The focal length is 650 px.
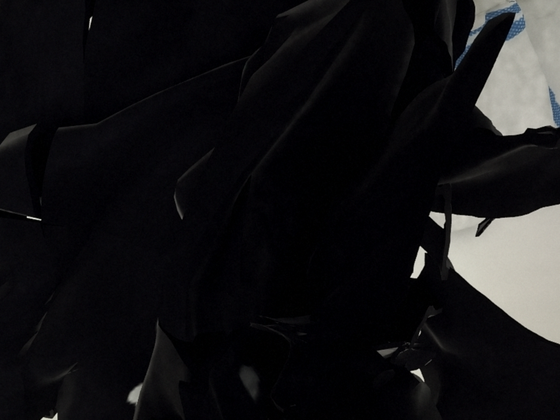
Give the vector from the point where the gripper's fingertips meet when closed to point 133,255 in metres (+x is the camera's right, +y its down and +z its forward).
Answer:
(-0.039, -0.034, 0.006)

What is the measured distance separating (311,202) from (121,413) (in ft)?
0.267

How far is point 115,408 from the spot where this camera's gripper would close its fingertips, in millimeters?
48

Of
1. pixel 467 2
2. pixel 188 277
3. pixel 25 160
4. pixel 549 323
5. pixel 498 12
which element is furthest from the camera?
pixel 549 323

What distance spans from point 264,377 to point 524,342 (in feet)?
0.451

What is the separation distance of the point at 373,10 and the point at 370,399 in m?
0.070

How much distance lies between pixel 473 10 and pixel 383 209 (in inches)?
4.90

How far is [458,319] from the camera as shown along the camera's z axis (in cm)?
25.3

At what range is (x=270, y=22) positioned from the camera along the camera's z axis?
183 millimetres

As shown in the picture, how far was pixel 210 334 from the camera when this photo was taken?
16.4 centimetres

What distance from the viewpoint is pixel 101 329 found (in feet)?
0.569

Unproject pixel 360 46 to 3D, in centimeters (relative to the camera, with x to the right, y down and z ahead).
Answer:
(1.6, -3.3, 13.1)

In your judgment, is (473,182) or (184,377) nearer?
(184,377)

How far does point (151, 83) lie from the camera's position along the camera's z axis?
19.1 cm

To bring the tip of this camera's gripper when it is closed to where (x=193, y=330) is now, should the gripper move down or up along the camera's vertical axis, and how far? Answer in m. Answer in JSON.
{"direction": "up", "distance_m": 0.025}

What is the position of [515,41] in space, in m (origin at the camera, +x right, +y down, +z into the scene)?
(0.158, -0.113, 0.437)

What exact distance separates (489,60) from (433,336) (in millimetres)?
191

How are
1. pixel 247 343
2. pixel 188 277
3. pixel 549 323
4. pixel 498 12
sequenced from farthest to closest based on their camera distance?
pixel 549 323 > pixel 498 12 > pixel 247 343 > pixel 188 277

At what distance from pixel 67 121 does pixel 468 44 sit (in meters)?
0.321

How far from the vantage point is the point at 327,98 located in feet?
0.443

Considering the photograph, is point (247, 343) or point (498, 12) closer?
point (247, 343)

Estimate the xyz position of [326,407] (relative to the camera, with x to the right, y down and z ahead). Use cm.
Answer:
(0.9, 3.6, 11.9)

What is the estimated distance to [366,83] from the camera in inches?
5.66

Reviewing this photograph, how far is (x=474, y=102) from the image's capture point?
0.113 metres

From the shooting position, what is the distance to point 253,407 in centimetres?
12.4

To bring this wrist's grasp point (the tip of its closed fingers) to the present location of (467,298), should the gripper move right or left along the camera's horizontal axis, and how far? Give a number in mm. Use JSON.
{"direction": "right", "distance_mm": 71}

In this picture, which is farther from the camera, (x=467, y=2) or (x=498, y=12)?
(x=498, y=12)
